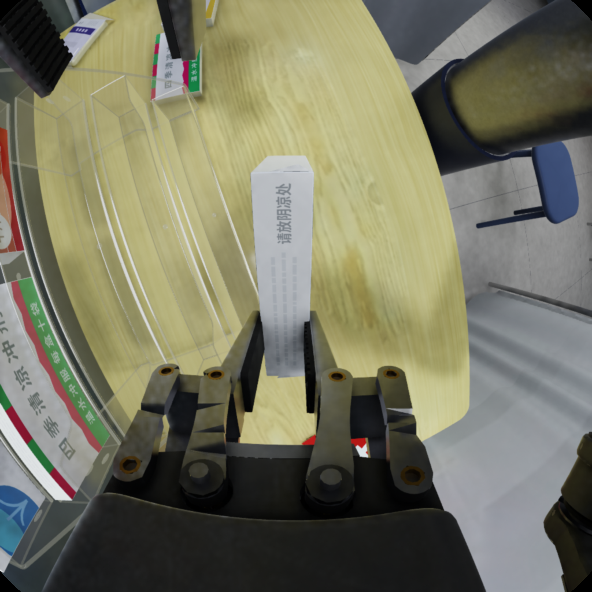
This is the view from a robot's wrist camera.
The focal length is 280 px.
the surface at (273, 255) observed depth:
12.6 centimetres
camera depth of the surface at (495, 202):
115.1 centimetres
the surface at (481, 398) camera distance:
60.7 centimetres
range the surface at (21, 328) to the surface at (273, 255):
16.6 centimetres
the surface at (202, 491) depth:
4.6 centimetres
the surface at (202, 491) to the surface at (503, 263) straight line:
166.8 centimetres
